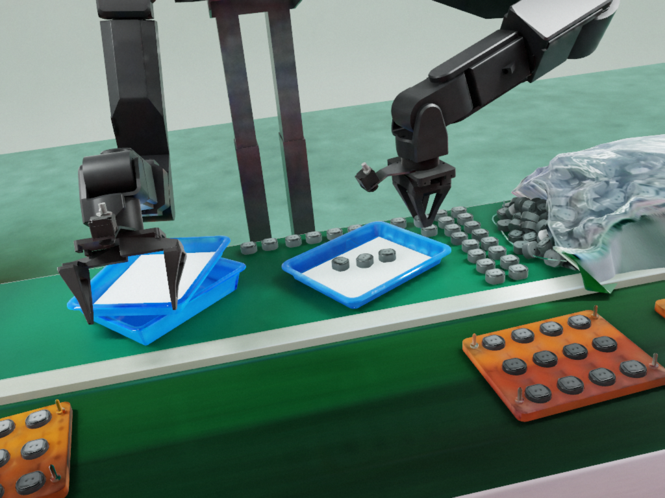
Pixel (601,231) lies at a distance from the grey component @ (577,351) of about 0.224 m.
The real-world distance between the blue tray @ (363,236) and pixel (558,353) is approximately 0.411 m.
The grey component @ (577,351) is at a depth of 0.761 m.
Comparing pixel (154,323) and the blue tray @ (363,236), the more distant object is the blue tray @ (363,236).
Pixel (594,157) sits 1.006 m from the camera.
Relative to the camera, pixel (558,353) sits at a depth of 0.769 m.
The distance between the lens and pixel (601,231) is 0.905 m.
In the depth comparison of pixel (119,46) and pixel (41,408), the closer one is pixel (41,408).
